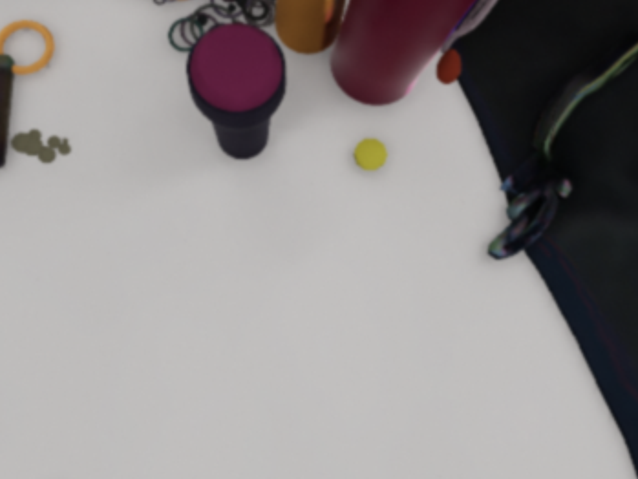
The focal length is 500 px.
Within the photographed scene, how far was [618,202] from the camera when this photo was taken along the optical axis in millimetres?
381

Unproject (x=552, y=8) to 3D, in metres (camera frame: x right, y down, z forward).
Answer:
(0.185, -0.187, 0.401)

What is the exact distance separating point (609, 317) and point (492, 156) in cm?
13.7

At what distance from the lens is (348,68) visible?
34.2cm

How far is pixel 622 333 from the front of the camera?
14.46 inches

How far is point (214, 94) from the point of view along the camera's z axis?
243 mm

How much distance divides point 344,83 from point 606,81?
0.203 meters

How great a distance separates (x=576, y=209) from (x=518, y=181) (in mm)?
47

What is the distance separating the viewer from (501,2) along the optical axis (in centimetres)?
39.7

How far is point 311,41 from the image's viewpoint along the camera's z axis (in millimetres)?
352

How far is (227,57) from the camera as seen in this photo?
244 millimetres

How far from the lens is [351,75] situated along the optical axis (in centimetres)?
34.6

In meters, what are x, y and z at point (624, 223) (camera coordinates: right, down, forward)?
(0.218, -0.014, 0.378)

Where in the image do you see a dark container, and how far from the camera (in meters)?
(244, 72), 0.244 meters
